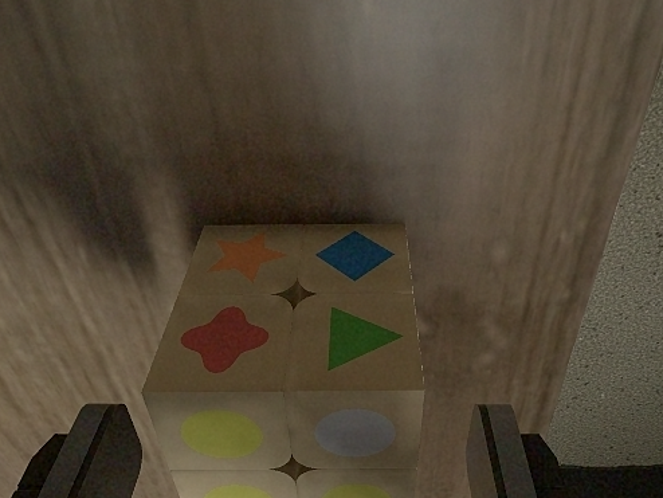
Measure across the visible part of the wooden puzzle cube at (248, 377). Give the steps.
Physical size: about 4.9 cm
Opposite edges: (146, 377), (422, 377)
Size in pixels = 422 - 146 = 276 px
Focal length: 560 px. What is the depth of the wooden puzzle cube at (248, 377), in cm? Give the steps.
Depth = focal length * physical size / size in pixels = 560 * 4.9 / 276 = 9.9 cm
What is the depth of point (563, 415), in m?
1.59
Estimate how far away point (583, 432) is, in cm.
163.8
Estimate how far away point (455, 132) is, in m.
0.12
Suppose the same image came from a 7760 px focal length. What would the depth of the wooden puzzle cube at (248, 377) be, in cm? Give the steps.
Depth = focal length * physical size / size in pixels = 7760 * 4.9 / 276 = 137.8 cm
